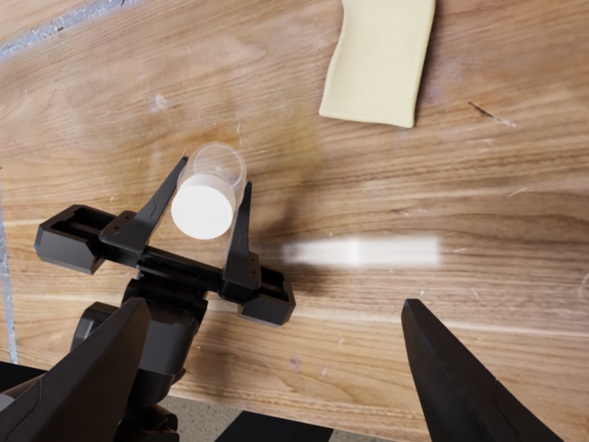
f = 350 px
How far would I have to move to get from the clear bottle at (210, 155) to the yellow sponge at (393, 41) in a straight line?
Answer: 17.4 cm
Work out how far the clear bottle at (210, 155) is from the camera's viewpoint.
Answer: 24.0 cm
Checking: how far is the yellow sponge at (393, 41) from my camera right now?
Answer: 28.2 cm
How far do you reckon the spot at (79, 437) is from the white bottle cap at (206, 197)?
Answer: 13.9 cm
